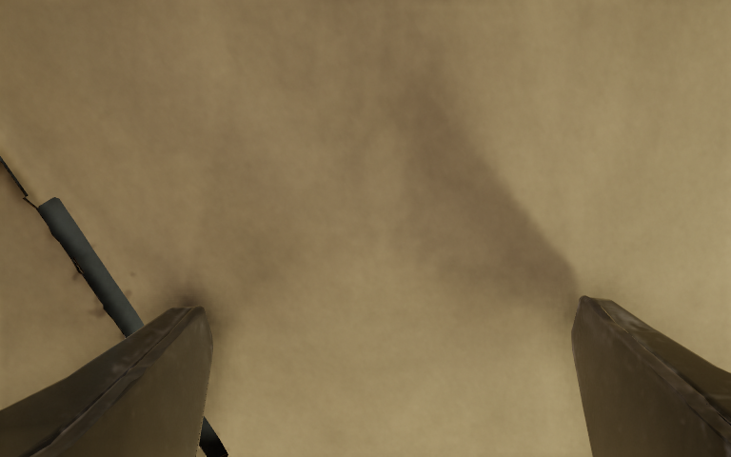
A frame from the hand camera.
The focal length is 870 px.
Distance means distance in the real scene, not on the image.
The spot at (667,181) and the spot at (207,162) are eight centimetres apart.
Relative to the camera, the spot at (602,447) sits at a depth of thirteen centimetres.
The spot at (667,181) lies at roughly fifteen centimetres from the camera.
The distance from the camera to the spot at (113,114) is fourteen centimetres.
In camera coordinates, the spot at (428,128) has a depth of fourteen centimetres.
In camera coordinates, the spot at (141,269) has a depth of fifteen centimetres.
From the viewpoint of this photo, the spot at (261,216) is fifteen centimetres away.
From the spot at (141,269) to the spot at (261,216) it is two centimetres.
